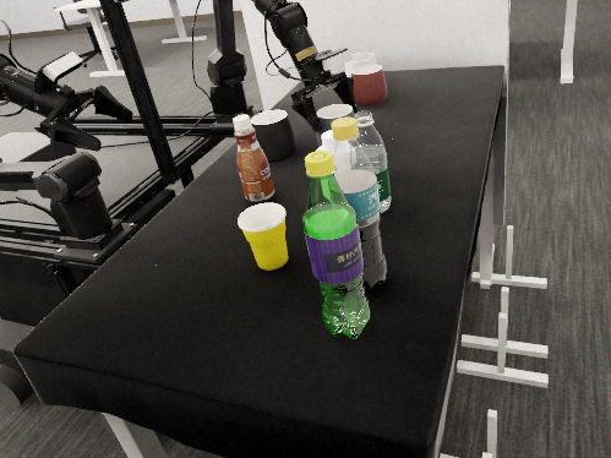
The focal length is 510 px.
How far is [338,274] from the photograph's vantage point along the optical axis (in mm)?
580

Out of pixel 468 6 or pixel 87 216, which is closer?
pixel 87 216

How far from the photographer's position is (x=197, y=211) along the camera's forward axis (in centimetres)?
99.7

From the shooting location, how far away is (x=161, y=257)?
88.1 cm

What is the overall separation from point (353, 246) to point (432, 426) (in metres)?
0.200

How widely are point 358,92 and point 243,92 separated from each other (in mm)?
346

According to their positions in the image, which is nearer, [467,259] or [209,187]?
[467,259]

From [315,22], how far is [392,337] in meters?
1.190

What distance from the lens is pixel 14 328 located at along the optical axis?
5.330ft

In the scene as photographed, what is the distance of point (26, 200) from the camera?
52.00 inches

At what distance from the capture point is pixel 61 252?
101.3 cm

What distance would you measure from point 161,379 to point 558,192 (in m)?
2.001

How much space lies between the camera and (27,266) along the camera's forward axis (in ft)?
4.661

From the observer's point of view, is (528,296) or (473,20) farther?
(528,296)

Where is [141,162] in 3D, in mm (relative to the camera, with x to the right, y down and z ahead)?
(-453, -185, 1421)

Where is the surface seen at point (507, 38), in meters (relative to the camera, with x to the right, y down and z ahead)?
(0.555, -0.523, 1.376)

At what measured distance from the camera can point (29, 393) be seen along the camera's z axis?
66.17 inches
